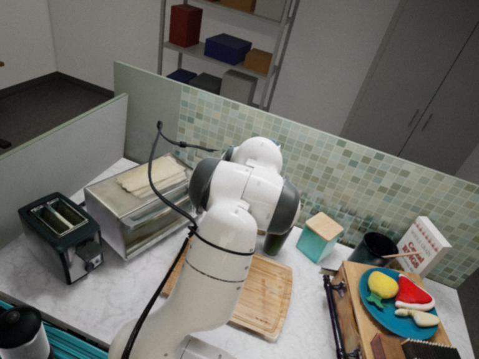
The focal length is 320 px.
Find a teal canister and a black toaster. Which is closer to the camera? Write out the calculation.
Teal canister: pixel (312, 244), depth ~ 126.6 cm
Black toaster: pixel (44, 217), depth ~ 103.0 cm
Depths: 103.0 < 126.6
Answer: black toaster
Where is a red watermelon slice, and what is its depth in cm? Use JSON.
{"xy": [416, 300], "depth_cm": 102.9}
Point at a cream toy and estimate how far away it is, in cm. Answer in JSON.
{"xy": [418, 319], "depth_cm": 98.5}
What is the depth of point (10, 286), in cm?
97.2
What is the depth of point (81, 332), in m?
0.921
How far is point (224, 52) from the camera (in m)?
2.700
